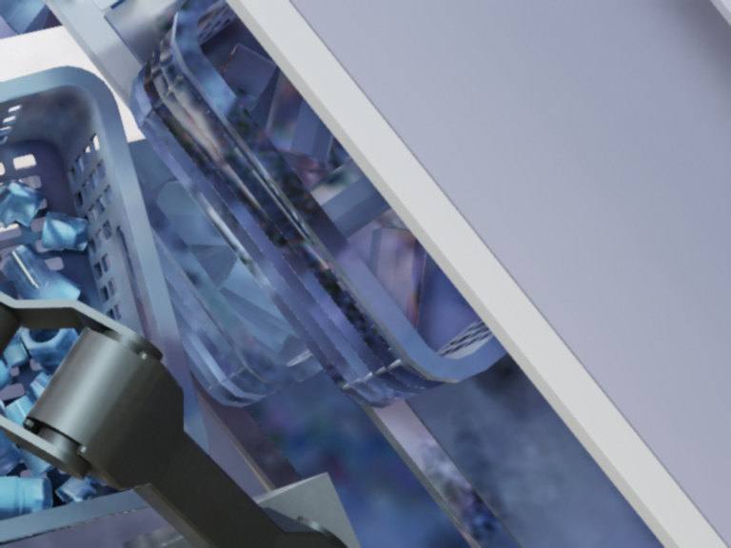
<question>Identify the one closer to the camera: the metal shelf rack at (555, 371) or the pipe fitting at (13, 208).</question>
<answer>Pretty sure it's the metal shelf rack.</answer>
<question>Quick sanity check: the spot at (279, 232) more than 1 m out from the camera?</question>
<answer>Yes</answer>
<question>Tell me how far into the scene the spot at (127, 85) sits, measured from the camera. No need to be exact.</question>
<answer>Estimated at 2.0 m.</answer>
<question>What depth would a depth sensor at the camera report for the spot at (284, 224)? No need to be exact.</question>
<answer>1.8 m.</answer>
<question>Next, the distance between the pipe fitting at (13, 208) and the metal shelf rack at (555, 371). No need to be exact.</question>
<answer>Somewhere around 0.6 m.</answer>
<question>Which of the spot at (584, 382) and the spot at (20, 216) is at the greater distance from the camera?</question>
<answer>The spot at (20, 216) is deeper.</answer>
